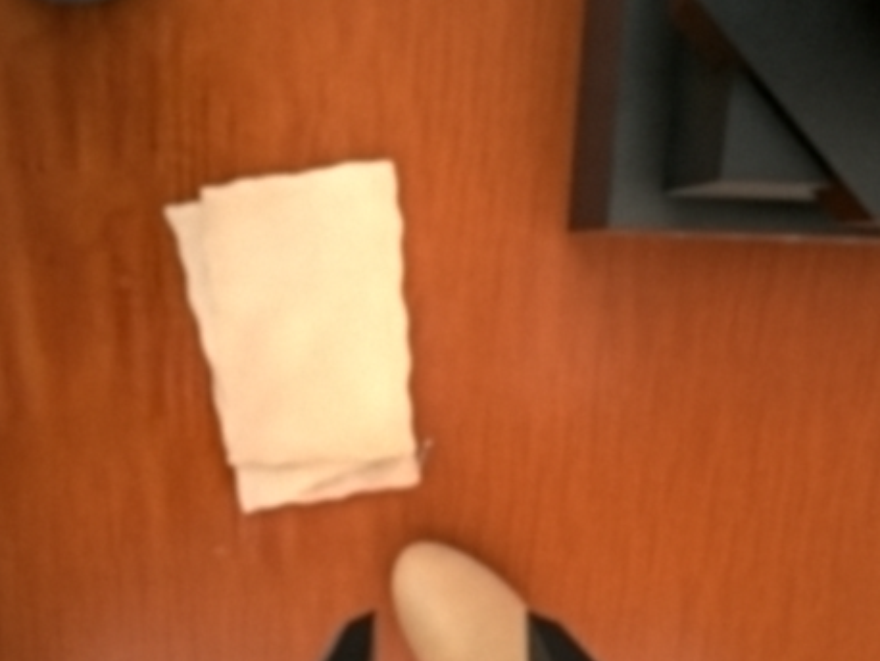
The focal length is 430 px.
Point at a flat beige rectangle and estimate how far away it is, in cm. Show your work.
Pixel: (319, 400)
Opposite edges: (277, 176), (327, 497)
Size in pixels = √((327 - 277)² + (497 - 176)²) = 325 px
Actual size ≈ 12.0 cm
Depth = focal length · actual size / size in pixels = 430 · 12.0 / 325 = 15.9 cm
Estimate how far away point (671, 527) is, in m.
0.167
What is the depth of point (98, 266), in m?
0.158
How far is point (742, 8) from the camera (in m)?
0.089
